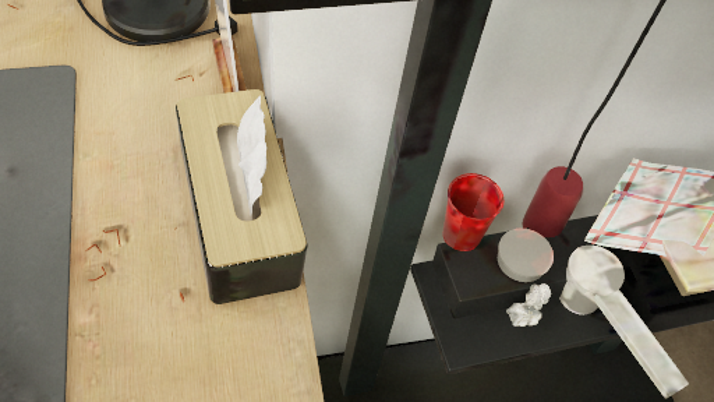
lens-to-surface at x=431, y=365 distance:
150.6 cm
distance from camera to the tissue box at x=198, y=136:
84.2 cm
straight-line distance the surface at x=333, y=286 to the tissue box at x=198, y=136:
52.7 cm
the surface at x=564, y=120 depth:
104.5 cm
